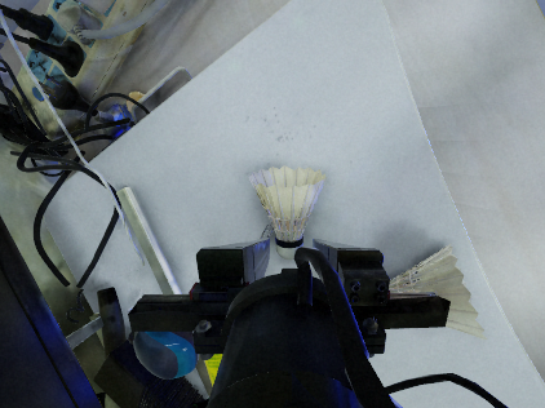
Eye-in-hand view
[request] Distance of the black plug seen at (65,54) from the gripper fingertips?
[reply] Straight-line range from the fingertips to the black plug seen at (65,54): 34.8 cm.
[request] What is the projected distance from the fingertips to the surface at (98,322) along the approach direction?
[reply] The axial distance from the jaws to the surface at (98,322) is 3.3 cm.
[request] In the wrist view, how should the gripper be shifted to sit in line with the black power plug seen at (70,93)?
[reply] The alignment correction needed for the black power plug seen at (70,93) in the tool frame is 26.2 cm left and 14.0 cm up.
[request] Give the straight-line distance between the surface at (137,94) and the tool tip.
[reply] The gap from the gripper tips to the surface at (137,94) is around 28.9 cm.
[request] I need to point straight at the surface at (306,182). How much left/right, how much up/down?
[reply] Lining the jaws up with the surface at (306,182) requires a translation of 1.4 cm right and 5.0 cm up.
[request] The black power plug seen at (70,93): still ahead of the fingertips after they advance 20 cm in the direction they face?
[reply] No
